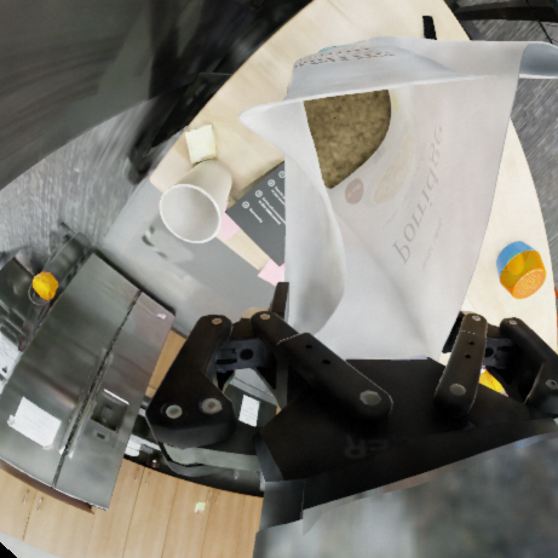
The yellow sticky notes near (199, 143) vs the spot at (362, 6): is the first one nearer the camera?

no

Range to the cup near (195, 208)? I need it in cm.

48.5 centimetres

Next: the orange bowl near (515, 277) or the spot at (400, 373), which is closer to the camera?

the spot at (400, 373)

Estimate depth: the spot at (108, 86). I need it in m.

0.451 metres

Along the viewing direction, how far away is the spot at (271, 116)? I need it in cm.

8.5 centimetres

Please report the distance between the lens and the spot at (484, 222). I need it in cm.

7.6 centimetres

